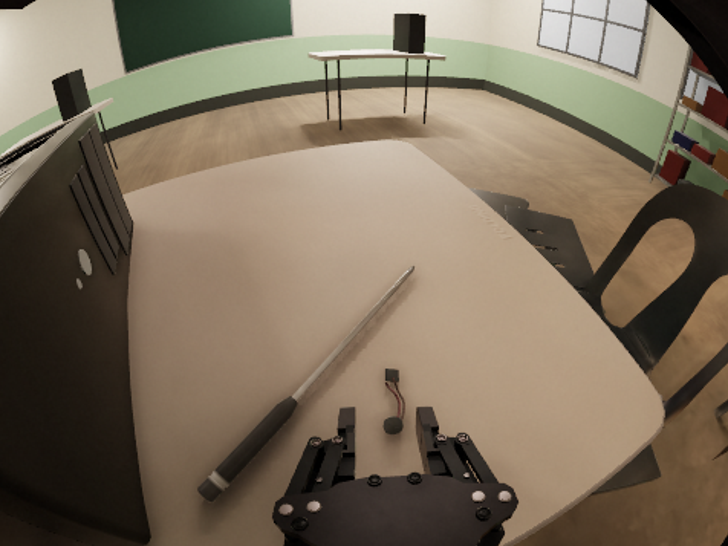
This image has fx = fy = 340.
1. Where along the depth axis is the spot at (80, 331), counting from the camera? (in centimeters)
17cm
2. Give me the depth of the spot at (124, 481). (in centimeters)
14cm
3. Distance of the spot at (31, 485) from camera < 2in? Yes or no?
No
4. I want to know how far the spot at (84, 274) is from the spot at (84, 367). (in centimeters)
8cm
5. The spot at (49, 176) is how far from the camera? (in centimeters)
17cm
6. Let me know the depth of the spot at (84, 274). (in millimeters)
199mm
